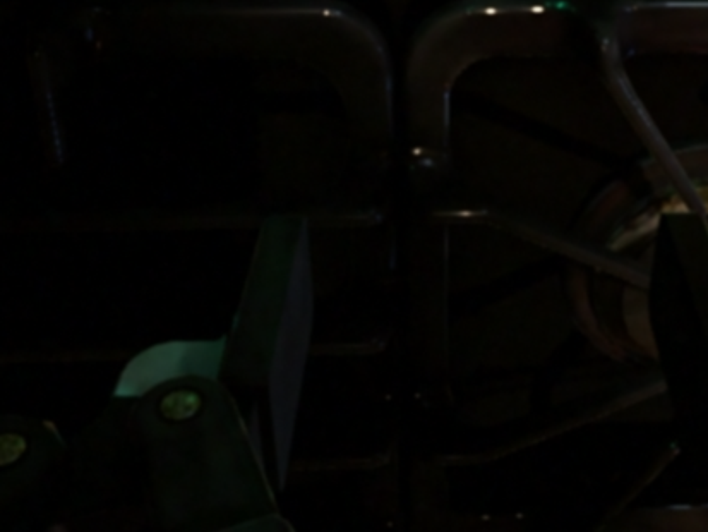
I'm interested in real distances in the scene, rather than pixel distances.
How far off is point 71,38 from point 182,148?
71mm

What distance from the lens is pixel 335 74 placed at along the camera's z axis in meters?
0.323

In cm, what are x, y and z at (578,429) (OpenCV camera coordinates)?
(9.8, 7.0, 43.5)

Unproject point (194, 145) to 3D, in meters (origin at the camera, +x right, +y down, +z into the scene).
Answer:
(-0.058, -0.045, 0.370)

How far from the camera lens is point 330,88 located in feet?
1.168

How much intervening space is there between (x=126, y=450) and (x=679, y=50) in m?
0.251

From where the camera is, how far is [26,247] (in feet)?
1.297

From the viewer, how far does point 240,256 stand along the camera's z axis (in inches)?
15.52

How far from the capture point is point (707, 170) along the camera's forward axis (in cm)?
36.2

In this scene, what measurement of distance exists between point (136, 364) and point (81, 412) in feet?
1.042

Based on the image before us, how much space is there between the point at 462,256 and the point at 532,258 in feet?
0.092

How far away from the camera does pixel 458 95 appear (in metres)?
0.355

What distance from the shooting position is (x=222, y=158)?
0.372 m

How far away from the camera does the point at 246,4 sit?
0.315 meters

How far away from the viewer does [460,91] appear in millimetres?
355

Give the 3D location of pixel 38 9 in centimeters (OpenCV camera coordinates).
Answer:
(-9.8, -8.1, 31.4)
